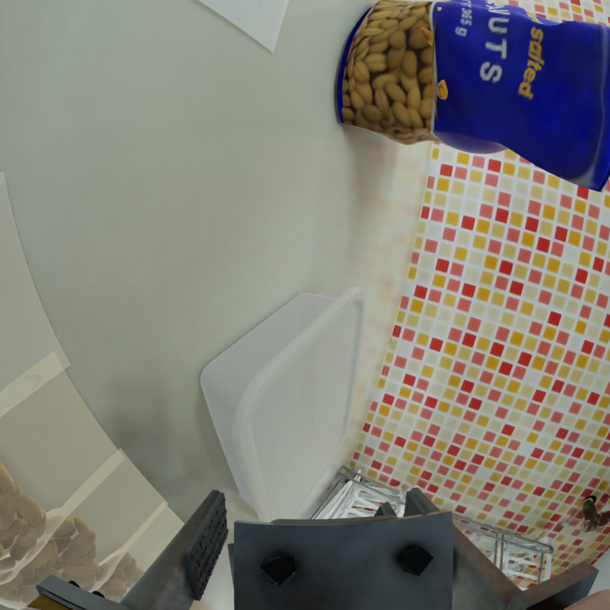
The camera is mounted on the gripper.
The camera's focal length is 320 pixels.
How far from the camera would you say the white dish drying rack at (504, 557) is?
330 millimetres
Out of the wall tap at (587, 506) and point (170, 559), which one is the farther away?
the wall tap at (587, 506)
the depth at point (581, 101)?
90 millimetres
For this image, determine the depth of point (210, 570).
86 millimetres
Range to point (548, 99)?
102 millimetres
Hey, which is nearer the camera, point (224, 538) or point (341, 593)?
point (341, 593)
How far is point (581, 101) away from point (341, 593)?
199 millimetres
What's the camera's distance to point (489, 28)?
100 millimetres
